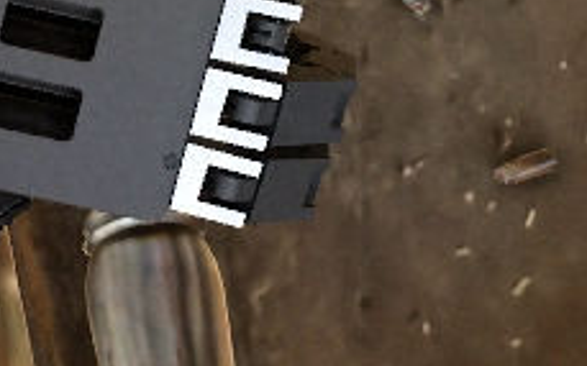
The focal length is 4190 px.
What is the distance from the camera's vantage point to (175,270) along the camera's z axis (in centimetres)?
164.4

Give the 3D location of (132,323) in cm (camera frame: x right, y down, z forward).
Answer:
(-6.3, 5.5, 163.6)

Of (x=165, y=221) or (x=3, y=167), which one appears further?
(x=165, y=221)

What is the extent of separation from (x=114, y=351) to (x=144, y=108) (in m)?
0.16

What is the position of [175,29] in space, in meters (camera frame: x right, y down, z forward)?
(-0.042, -0.055, 1.501)

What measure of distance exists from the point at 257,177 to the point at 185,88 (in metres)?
0.05

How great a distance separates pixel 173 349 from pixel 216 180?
131 millimetres

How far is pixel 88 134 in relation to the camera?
1.50 metres

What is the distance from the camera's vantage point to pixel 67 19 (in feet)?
5.00

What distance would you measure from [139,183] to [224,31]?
0.06 m

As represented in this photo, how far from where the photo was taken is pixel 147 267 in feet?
5.39

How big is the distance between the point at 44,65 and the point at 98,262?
17.7 cm

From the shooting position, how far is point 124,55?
1499 mm

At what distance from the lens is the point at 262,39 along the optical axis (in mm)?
1509

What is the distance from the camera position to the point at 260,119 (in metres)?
1.52

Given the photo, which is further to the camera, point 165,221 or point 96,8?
point 165,221

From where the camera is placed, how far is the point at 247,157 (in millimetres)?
1521

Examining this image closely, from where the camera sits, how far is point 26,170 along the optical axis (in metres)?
1.50

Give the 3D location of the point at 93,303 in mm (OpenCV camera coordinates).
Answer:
(-79, 48, 1653)

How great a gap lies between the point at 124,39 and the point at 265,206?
8.9 centimetres
